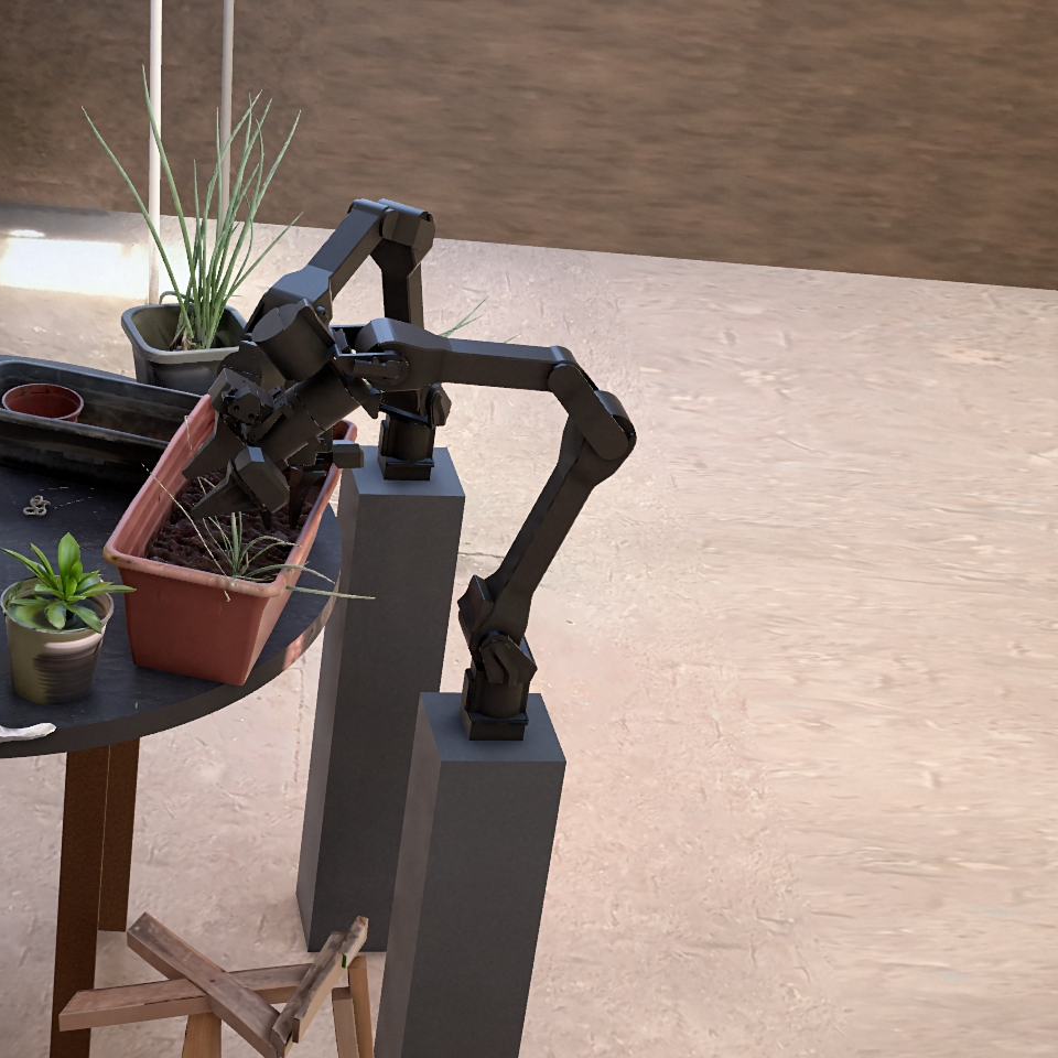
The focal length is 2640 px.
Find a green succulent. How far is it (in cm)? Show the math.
Position in the image: (77, 606)
Endpoints: (60, 542), (83, 698)
Size in pixels = √((83 − 60)² + (698 − 542)²) = 158 px
Real size ≈ 17.3 cm
Depth = focal length × real size / size in pixels = 2640 × 17.3 / 158 = 289.1 cm
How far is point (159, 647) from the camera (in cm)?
294.7
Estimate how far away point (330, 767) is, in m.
3.600
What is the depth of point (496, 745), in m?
2.903
